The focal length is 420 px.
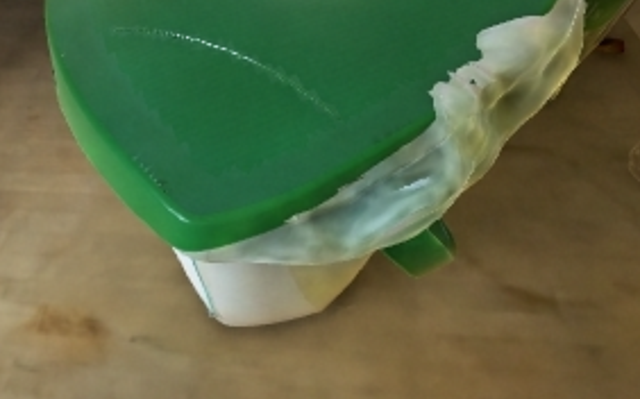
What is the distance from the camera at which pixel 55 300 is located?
0.297m

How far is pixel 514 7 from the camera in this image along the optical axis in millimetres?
177

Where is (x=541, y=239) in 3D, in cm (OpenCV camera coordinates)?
(17.1, 3.9, 41.7)

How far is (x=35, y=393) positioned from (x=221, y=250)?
24.2 centimetres

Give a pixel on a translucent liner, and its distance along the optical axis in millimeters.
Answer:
(468, 116), 154 millimeters

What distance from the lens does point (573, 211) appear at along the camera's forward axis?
442mm

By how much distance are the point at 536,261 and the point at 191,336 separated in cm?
29.0

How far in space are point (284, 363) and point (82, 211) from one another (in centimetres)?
22.9

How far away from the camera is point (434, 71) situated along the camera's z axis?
15.9 cm

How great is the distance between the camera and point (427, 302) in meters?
0.360

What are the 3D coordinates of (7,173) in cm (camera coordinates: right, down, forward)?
(-32.1, -2.6, 36.2)

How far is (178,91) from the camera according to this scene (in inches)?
5.86

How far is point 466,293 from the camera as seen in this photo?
0.371 metres

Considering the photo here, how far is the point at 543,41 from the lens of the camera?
0.556ft

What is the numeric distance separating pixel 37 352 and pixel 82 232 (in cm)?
11.1
